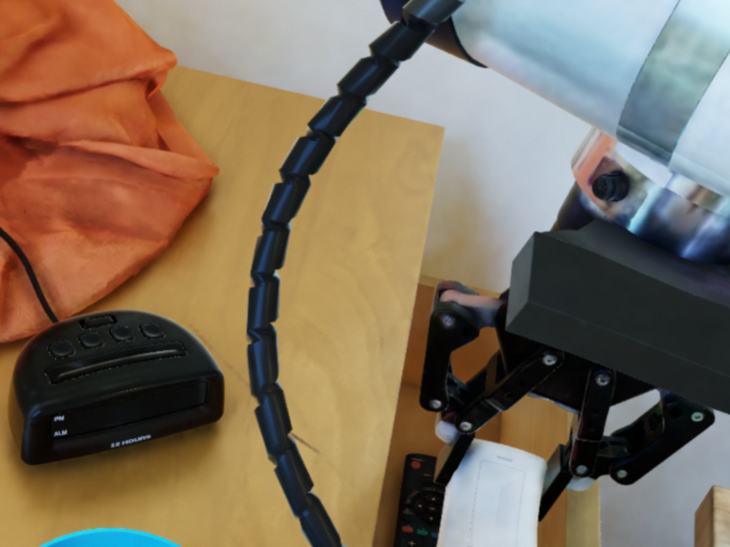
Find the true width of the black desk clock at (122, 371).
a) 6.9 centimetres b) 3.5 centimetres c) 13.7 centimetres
a) 6.9 centimetres
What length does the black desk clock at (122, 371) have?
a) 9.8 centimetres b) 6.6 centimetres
a) 9.8 centimetres
